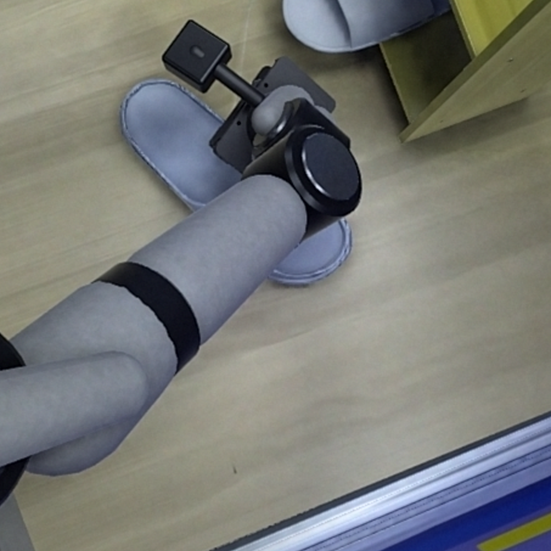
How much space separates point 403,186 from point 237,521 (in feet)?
1.28

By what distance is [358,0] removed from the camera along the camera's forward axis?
69.7cm

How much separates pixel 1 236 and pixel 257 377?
0.966ft

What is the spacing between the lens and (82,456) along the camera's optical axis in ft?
1.07

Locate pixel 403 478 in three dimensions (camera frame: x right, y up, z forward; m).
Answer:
(0.138, -0.220, 0.792)

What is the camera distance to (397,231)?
2.576 ft

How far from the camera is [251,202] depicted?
42.7 centimetres

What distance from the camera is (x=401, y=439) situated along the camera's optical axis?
2.529 feet

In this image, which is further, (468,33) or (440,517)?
(440,517)

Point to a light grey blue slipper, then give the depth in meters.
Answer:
(361, 3), 0.697 meters

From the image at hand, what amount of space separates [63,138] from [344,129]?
290mm

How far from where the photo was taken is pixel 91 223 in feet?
2.49

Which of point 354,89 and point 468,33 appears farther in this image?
point 354,89

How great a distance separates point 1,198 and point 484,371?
0.53m

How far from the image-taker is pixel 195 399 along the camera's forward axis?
0.76m

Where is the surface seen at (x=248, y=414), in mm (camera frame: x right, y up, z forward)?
(-28, -143, 760)

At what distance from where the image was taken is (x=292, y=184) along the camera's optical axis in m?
0.45

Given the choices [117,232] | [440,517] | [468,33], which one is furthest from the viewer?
[440,517]
